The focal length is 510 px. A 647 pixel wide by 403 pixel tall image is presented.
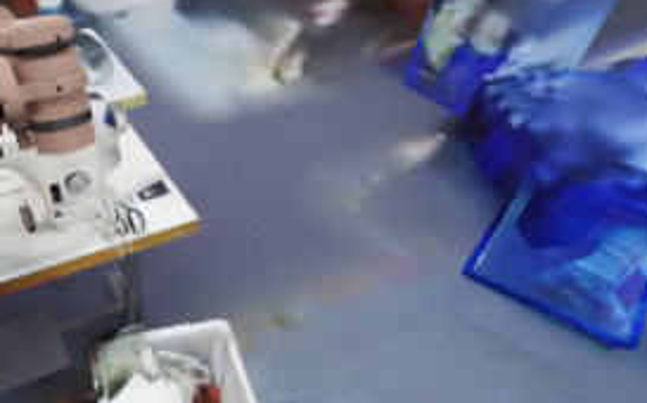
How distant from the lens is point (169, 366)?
1.122m

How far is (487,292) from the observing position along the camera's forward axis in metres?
1.938

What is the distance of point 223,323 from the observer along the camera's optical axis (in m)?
1.199

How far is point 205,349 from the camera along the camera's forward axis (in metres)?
1.214

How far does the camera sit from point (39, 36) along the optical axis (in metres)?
0.558

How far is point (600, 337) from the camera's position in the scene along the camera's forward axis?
180.8 cm

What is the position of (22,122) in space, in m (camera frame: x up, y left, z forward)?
(0.105, 0.374, 0.580)

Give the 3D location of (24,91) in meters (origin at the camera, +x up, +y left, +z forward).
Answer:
(0.137, 0.358, 0.566)

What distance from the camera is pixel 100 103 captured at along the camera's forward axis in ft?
3.413

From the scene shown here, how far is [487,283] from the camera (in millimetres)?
1884
